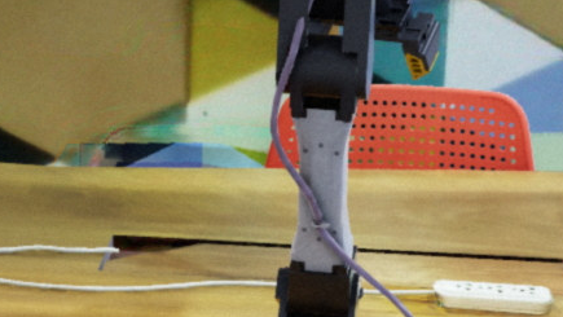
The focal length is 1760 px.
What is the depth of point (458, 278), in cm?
231.0
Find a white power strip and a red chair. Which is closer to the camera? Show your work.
White power strip: at (489, 291), depth ≈ 221.2 cm
Red chair: at (506, 105), depth ≈ 281.2 cm
Compare the depths: 221.2 < 281.2
Closer: white power strip
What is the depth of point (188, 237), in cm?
241.3
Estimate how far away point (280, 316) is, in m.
1.887
